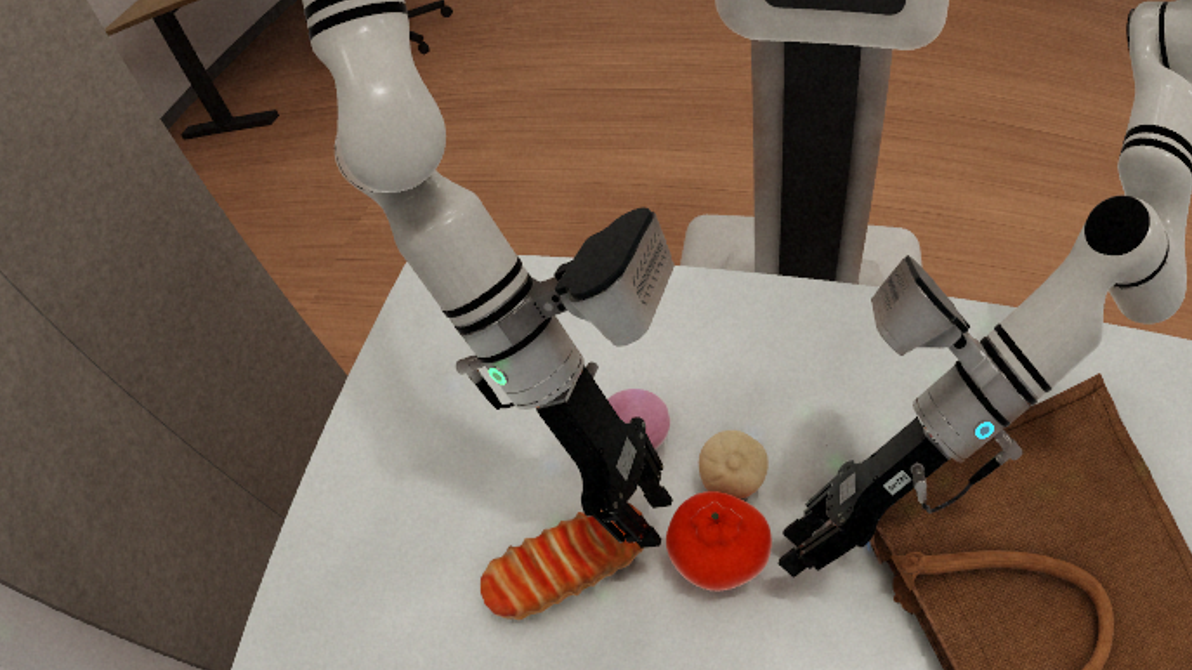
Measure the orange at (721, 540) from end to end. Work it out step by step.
Actual size ≈ 8.3 cm
Edges: (666, 540), (772, 540)
Size in the image = 772 − 666 = 106 px
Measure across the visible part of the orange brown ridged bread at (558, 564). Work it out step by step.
Actual size ≈ 6.0 cm
Edges: (542, 531), (573, 595)
Size in the image = √((573 − 542)² + (595 − 531)²) = 71 px
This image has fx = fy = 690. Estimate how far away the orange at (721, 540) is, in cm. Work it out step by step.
Depth = focal length × actual size ÷ size in the image = 690 × 8.3 ÷ 106 = 54.0 cm
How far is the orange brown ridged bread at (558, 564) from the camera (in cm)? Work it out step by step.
Depth = focal length × actual size ÷ size in the image = 690 × 6.0 ÷ 71 = 58.3 cm
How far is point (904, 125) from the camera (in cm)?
195.6
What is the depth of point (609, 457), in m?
0.47
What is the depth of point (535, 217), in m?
1.90
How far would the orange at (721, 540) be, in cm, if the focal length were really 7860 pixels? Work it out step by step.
Depth = focal length × actual size ÷ size in the image = 7860 × 8.3 ÷ 106 = 615.5 cm
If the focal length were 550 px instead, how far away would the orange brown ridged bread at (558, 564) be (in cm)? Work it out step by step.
Depth = focal length × actual size ÷ size in the image = 550 × 6.0 ÷ 71 = 46.5 cm
